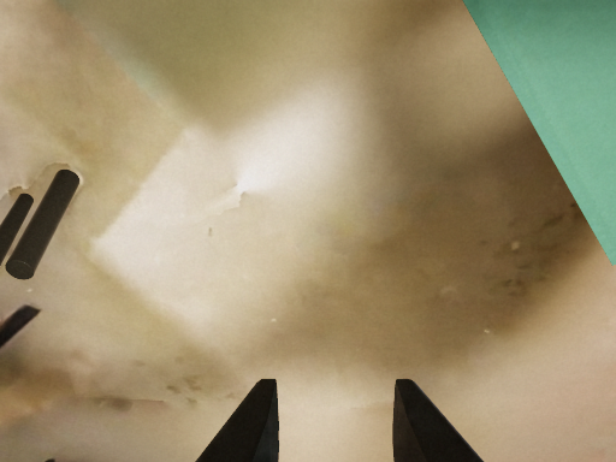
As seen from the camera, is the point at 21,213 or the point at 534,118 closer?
the point at 534,118

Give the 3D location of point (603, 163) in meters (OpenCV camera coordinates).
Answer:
(0.139, -0.032, 0.307)

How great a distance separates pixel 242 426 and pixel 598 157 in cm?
26.5

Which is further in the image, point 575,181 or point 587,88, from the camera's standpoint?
point 575,181

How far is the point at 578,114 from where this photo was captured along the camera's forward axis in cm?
29.1

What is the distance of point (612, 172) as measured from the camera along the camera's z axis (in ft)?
1.020

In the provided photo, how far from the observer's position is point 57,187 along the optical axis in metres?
1.129

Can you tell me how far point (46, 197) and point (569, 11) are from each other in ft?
3.312

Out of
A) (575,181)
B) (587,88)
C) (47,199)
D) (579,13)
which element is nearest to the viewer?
(579,13)

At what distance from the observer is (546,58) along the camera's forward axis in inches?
10.79

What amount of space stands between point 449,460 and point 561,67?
9.28 inches

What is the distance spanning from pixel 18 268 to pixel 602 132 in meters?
0.921

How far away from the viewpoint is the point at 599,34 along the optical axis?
267 millimetres

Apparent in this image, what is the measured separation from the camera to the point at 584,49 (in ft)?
0.890

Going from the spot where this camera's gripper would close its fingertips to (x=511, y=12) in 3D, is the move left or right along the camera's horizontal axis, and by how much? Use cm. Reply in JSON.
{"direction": "right", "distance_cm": 7.7}

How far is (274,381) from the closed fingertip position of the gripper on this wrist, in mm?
13

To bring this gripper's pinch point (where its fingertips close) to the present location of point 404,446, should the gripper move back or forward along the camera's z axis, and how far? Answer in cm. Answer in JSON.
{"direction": "back", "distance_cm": 1.8}

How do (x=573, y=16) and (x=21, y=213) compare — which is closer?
(x=573, y=16)

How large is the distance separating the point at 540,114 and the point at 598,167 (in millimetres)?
44

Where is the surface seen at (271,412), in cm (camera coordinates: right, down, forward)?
(-0.6, 2.8, 10.3)

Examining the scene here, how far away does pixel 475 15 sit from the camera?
0.263m

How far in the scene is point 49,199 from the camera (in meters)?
1.104

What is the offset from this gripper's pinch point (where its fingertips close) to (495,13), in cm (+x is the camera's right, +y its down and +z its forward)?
(7.0, -11.9, 14.5)

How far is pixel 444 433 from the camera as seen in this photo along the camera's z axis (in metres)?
0.090

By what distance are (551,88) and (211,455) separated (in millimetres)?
249

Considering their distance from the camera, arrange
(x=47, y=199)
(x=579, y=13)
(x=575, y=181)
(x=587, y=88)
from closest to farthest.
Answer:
(x=579, y=13) < (x=587, y=88) < (x=575, y=181) < (x=47, y=199)

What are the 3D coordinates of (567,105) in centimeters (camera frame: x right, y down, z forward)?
(11.5, -5.6, 28.8)
